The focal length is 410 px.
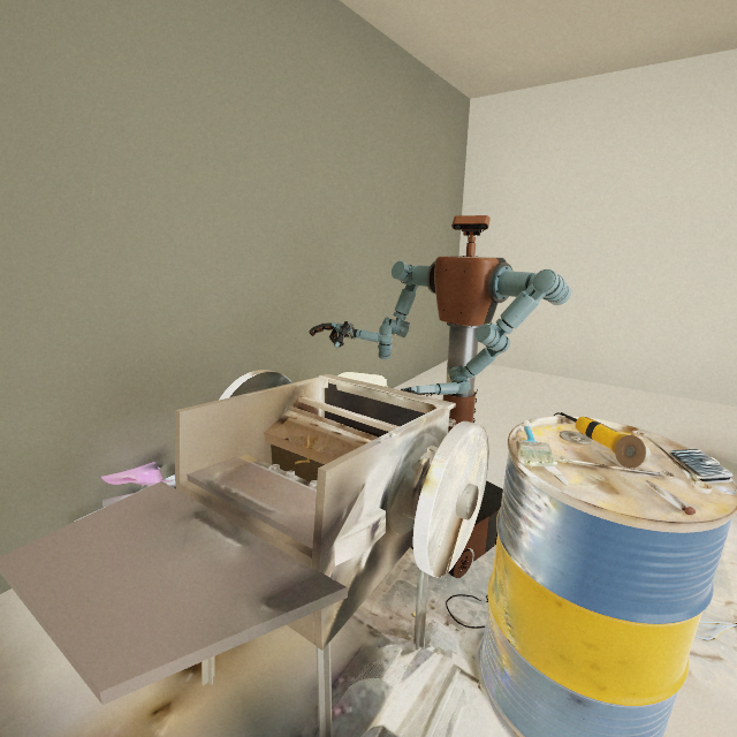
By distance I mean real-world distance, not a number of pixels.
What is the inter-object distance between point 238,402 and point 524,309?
1.085 metres

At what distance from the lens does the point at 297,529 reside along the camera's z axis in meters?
1.034

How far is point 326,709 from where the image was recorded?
3.739 feet

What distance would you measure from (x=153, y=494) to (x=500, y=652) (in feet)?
4.115

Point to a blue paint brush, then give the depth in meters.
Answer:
[531, 454], 1.264 meters

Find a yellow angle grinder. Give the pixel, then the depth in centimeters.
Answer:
(631, 451), 124.7 centimeters

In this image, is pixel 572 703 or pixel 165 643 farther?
pixel 572 703

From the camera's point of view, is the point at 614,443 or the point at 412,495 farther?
the point at 614,443

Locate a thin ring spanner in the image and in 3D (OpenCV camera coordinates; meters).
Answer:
(660, 475), at (0.850, 0.310, 1.199)

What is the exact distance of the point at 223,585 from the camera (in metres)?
0.924

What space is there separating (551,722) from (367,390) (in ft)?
3.947

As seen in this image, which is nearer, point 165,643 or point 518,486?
point 165,643

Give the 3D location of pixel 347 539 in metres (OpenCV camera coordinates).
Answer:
(-0.052, 0.420, 1.011)

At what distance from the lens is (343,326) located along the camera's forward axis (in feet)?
6.489

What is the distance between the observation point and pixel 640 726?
119.4 centimetres

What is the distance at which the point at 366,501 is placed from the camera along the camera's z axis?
1085 millimetres

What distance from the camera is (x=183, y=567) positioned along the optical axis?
3.199ft

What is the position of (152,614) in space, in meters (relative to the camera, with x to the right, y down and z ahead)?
(-0.446, 0.508, 0.851)

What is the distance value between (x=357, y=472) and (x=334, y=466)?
104 mm

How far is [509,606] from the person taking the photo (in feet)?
4.378
